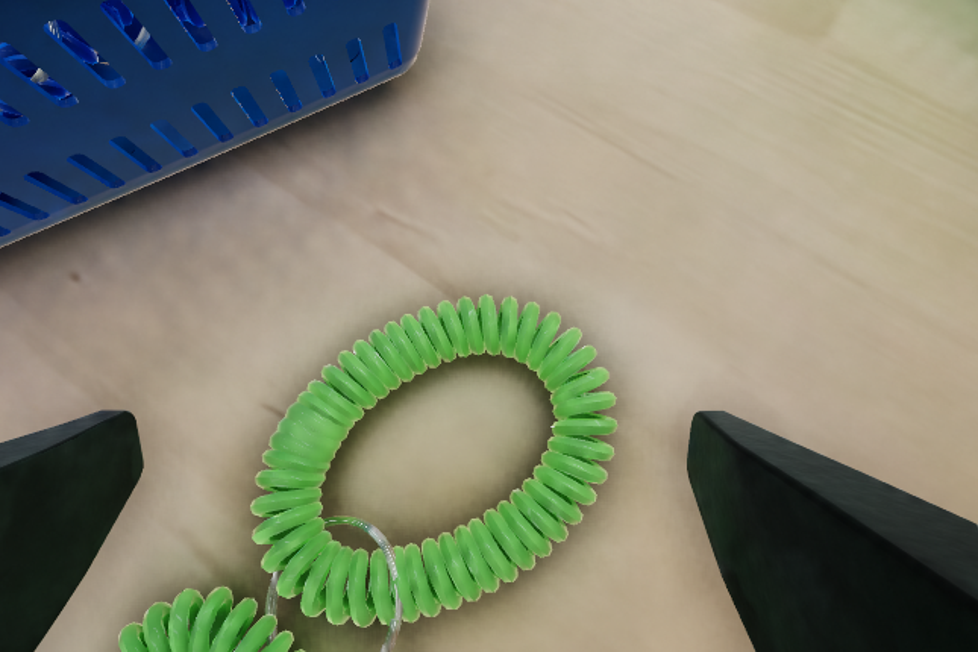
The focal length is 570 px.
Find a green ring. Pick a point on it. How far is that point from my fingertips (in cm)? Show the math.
Where the fingertips would meet: at (415, 447), depth ≈ 8.3 cm
Green ring: at (426, 344), depth ≈ 9.5 cm
Forward = object depth - fingertip depth = 9.5 - 8.3 = 1.2 cm
Right of the fingertips ≈ 0.0 cm
Down from the fingertips ≈ -1.4 cm
Straight-line distance = sqrt(forward^2 + right^2 + down^2) = sqrt(1.2^2 + 0.0^2 + (-1.4)^2) = 1.8 cm
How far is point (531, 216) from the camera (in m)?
0.113
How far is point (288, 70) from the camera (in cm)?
9.9
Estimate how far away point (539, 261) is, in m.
0.110
